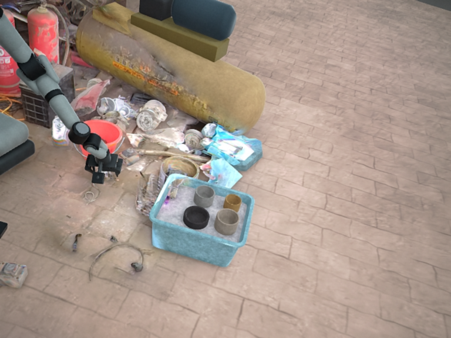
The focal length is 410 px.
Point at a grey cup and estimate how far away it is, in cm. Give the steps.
Pixel: (200, 196)
Edges: (194, 193), (213, 199)
Span in the image = √((213 − 194)² + (199 − 193)²) = 20 px
Real span ≈ 7.0 cm
Depth = focal length × real span ÷ span in the image = 410 × 7.0 ÷ 20 = 143.5 cm
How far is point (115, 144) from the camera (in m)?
1.680
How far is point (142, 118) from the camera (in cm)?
188.1
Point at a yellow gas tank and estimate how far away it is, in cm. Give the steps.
Pixel: (166, 70)
Edges: (83, 17), (261, 80)
Span in the image = √((261 − 83)² + (80 − 17)²) = 189 px
Real span ≈ 88.6 cm
Depth = focal length × real span ÷ span in the image = 410 × 88.6 ÷ 189 = 192.2 cm
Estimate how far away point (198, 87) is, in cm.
181.2
